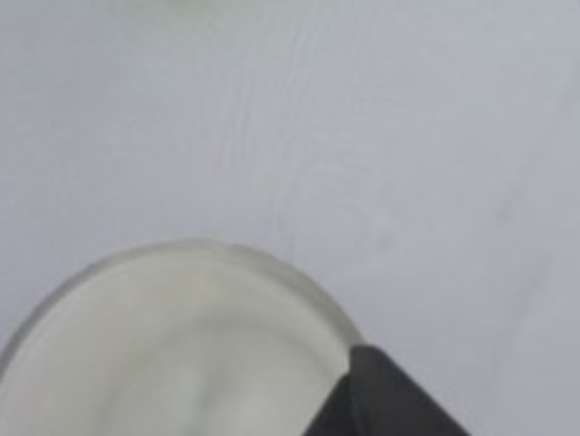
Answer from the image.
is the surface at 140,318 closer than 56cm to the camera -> Yes.
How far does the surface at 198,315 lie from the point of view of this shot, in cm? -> The depth is 26.5cm.
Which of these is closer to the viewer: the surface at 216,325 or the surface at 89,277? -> I'd say the surface at 89,277.
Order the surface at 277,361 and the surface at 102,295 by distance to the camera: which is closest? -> It's the surface at 102,295.
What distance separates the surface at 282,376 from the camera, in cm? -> Approximately 27.3cm.
